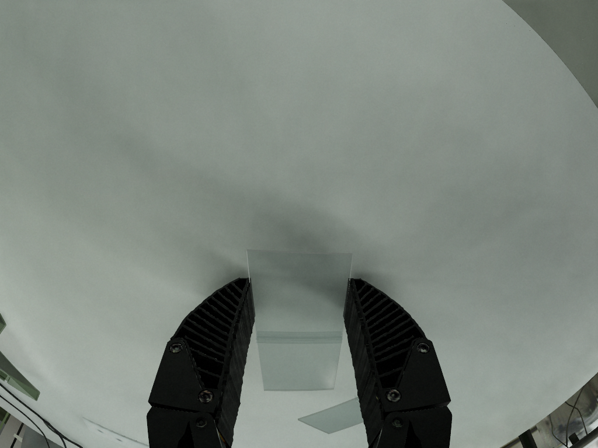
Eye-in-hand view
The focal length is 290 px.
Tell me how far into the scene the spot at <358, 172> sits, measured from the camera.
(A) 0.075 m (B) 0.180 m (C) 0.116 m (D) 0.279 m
C
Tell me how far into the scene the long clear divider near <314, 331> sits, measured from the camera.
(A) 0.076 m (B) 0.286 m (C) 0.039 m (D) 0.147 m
D
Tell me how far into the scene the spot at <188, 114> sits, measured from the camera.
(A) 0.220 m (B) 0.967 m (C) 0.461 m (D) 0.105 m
D
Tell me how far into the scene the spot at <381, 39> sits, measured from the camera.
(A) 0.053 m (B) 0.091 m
B
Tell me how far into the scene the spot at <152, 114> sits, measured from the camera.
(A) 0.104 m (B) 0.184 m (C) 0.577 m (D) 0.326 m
A
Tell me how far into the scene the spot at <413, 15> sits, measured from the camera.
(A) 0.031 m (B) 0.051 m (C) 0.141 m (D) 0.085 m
D
